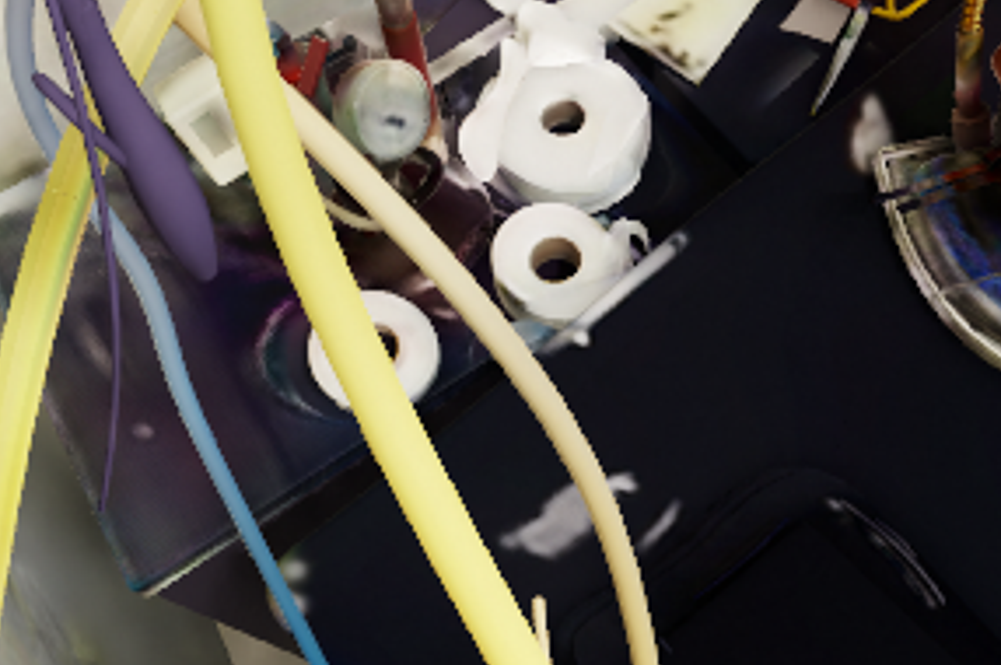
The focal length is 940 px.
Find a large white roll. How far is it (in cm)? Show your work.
Location: (600, 148)
Opposite edges: (504, 131), (650, 139)
Size in pixels = sqrt((650 - 504)^2 + (139 - 131)^2) = 146 px
True size ≈ 11.0 cm
Distance from the camera = focal length * true size / size in pixels = 940 * 11.0 / 146 = 70.8 cm
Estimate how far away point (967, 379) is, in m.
0.59
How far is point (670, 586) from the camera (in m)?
0.54
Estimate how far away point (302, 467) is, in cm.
66.1
